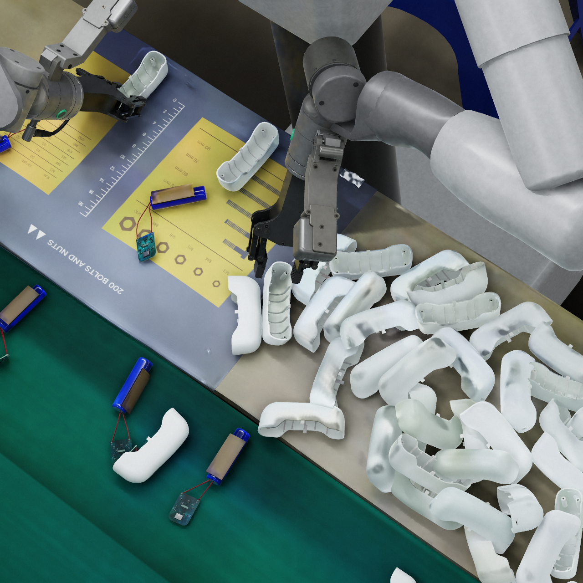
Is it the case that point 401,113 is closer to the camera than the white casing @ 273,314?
yep
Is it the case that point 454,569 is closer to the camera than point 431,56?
yep
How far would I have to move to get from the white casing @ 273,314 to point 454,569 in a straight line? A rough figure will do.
37 centimetres
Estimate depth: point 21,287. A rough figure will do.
204 centimetres
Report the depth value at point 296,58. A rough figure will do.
197 centimetres
